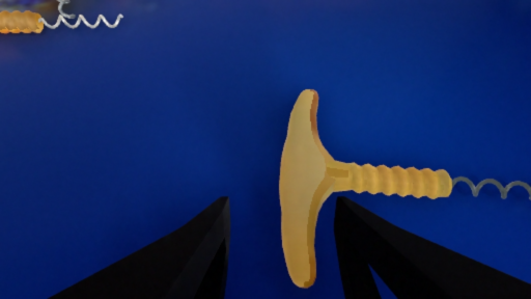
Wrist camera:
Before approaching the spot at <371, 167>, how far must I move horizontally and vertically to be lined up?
Right 3 centimeters, up 1 centimeter.
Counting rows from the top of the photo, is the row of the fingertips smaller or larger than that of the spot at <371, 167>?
The row number is larger for the fingertips.
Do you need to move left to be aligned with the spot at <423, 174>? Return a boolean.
False
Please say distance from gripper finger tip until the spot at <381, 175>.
4 centimeters.
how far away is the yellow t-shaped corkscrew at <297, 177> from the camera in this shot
12 centimeters.
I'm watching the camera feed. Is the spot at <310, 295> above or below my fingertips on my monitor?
In the 2D image, the spot at <310, 295> is below the fingertips.
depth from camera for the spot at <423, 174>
13 centimeters.
